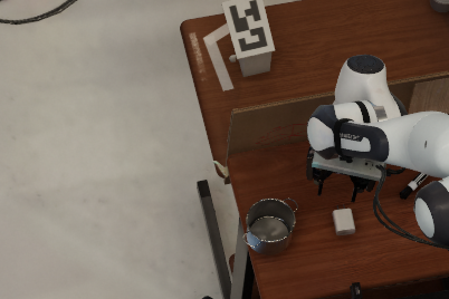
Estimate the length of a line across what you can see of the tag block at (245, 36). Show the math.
Real size ≈ 8.6 cm
Edges: (231, 39), (271, 33)
Apparent size = √((271 − 231)² + (39 − 33)²) = 40 px
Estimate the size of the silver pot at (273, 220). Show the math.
Real size ≈ 11.2 cm
Edges: (264, 254), (274, 198)
Apparent size = √((274 − 264)² + (254 − 198)²) = 57 px
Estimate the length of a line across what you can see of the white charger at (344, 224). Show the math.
Real size ≈ 5.0 cm
Edges: (341, 209), (346, 234)
Apparent size = √((346 − 341)² + (234 − 209)²) = 25 px
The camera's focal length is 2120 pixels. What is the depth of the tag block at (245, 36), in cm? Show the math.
Distance = focal length × real size / apparent size = 2120 × 8.6 / 40 = 455.8 cm
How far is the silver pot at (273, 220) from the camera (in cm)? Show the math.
Distance = focal length × real size / apparent size = 2120 × 11.2 / 57 = 416.6 cm
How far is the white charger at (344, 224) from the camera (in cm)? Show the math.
Distance = focal length × real size / apparent size = 2120 × 5.0 / 25 = 424.0 cm
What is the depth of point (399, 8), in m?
4.639
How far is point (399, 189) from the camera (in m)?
4.280
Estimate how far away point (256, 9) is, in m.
4.493
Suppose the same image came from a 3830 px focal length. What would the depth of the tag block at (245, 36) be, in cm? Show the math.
Distance = focal length × real size / apparent size = 3830 × 8.6 / 40 = 823.5 cm
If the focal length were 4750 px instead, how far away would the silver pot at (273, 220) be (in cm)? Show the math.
Distance = focal length × real size / apparent size = 4750 × 11.2 / 57 = 933.3 cm
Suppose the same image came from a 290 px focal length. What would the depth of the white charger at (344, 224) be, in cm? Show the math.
Distance = focal length × real size / apparent size = 290 × 5.0 / 25 = 58.0 cm
